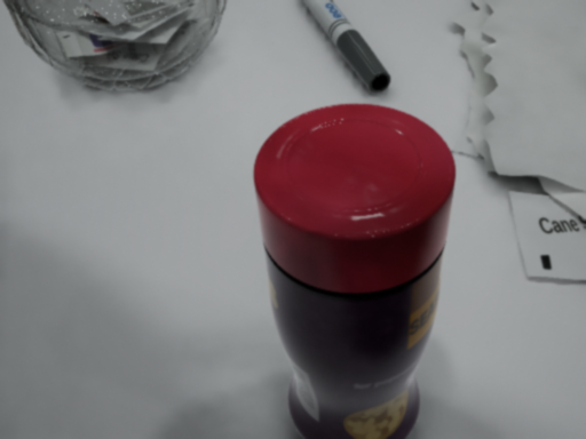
1. If I'm looking through this camera, how far away is the clear glass bowl @ (x=140, y=52) in mm? Answer in a sentence.
The depth of the clear glass bowl @ (x=140, y=52) is 365 mm.
2. please estimate depth for the surface at (x=55, y=348)
[mm] Answer in a sentence.
The distance from the camera to the surface at (x=55, y=348) comes out to 288 mm.
3. What is the distance between the camera and the surface at (x=530, y=202) in mm? Answer in a sentence.
From the lens, the surface at (x=530, y=202) is about 323 mm away.
4. For this image, determine the depth of the surface at (x=283, y=136). [mm] Answer in a sentence.
The z-distance from the camera to the surface at (x=283, y=136) is 182 mm.
5. From the camera, how far is the surface at (x=261, y=337) in mm? Answer in a sentence.
Looking through the camera, the surface at (x=261, y=337) is about 285 mm away.
6. Range to the surface at (x=80, y=220) in mm? Answer in a sentence.
The distance from the camera to the surface at (x=80, y=220) comes out to 338 mm.
